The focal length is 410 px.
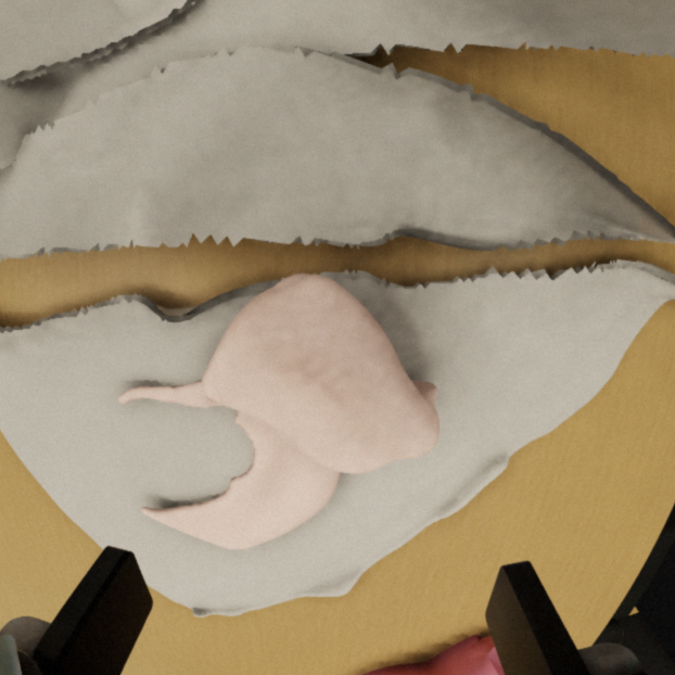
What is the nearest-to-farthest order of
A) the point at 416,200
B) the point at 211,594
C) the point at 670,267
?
the point at 416,200
the point at 670,267
the point at 211,594

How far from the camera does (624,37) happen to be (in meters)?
0.089

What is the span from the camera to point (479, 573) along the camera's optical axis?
236 millimetres

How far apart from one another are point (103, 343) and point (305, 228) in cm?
12.2

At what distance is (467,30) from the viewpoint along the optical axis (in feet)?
0.383

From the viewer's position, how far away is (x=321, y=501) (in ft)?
0.645

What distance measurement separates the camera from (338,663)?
267 millimetres

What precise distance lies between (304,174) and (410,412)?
0.316 feet

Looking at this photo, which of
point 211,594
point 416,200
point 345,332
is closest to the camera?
point 345,332

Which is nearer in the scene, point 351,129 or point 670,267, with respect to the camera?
point 351,129

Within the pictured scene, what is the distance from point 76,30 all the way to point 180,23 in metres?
0.052

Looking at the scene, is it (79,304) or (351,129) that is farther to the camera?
(79,304)

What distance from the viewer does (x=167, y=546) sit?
0.226 m

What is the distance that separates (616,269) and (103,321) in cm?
25.5

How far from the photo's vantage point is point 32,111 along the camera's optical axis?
13.8 centimetres

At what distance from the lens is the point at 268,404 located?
0.166m

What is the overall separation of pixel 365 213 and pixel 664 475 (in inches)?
10.89

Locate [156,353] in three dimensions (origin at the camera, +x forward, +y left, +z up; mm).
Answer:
(190, 88, -10)

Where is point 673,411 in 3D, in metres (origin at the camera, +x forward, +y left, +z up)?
(0.206, -0.217, -0.058)

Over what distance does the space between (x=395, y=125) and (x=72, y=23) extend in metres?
0.161

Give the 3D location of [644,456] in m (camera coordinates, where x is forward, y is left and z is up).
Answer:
(0.214, -0.199, -0.087)

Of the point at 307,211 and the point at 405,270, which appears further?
the point at 405,270

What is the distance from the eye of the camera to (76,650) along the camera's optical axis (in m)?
0.052
